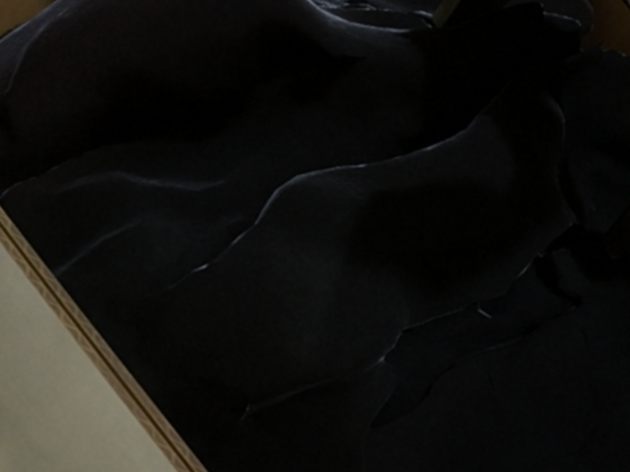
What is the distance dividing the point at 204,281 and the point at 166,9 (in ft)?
0.318

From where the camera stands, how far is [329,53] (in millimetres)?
493

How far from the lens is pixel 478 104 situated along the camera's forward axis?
0.508m

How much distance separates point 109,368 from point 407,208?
0.403 feet

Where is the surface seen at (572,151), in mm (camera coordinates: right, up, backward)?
(81, 27, -507)

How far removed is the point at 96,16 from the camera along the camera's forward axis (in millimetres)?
501

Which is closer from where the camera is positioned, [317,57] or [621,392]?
[621,392]

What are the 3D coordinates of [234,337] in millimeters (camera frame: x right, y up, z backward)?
(-22, -28, -438)

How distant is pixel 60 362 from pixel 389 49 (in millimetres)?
175

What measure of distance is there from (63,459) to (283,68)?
17.0cm

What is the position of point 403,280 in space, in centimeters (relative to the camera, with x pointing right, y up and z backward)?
(2.4, -1.2, -44.5)

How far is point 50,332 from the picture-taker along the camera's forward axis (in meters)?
0.371

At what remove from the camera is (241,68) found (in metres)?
0.494

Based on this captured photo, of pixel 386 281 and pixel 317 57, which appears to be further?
pixel 317 57

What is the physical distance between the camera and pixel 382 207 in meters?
0.455

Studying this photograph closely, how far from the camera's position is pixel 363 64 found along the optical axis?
1.627 feet

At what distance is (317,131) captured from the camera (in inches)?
19.51

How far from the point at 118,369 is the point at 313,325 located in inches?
3.23

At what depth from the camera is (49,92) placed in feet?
1.640

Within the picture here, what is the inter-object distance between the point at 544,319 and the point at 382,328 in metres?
0.063
